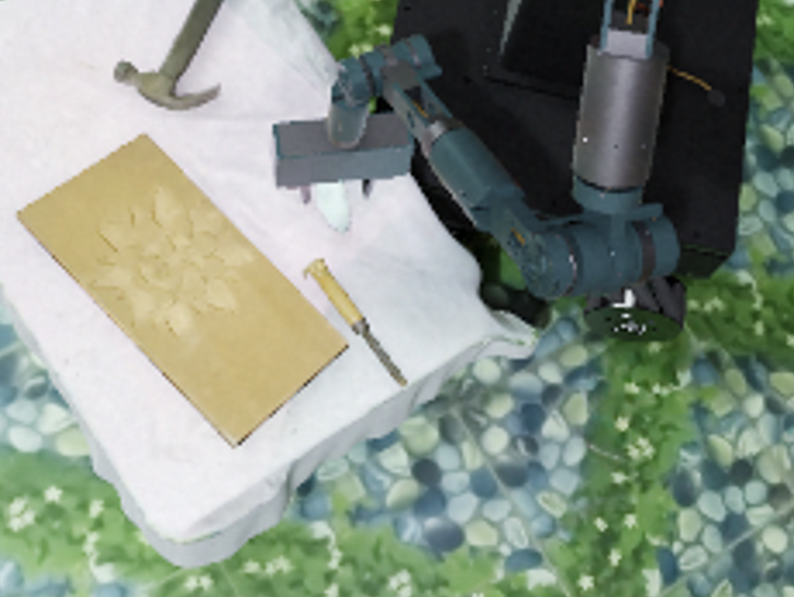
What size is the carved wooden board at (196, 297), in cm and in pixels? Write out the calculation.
Actual span ≈ 36.5 cm
Opposite edges: (76, 173), (293, 397)
Span in pixels = sqrt((293 - 76)^2 + (397 - 173)^2) = 312 px
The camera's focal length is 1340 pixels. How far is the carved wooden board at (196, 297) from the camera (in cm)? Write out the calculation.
Depth = focal length * actual span / span in pixels = 1340 * 36.5 / 312 = 156.8 cm
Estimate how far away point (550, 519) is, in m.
2.031
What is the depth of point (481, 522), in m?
2.004
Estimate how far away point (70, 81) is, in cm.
161.3
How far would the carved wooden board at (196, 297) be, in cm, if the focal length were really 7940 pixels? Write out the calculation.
Depth = focal length * actual span / span in pixels = 7940 * 36.5 / 312 = 928.9 cm
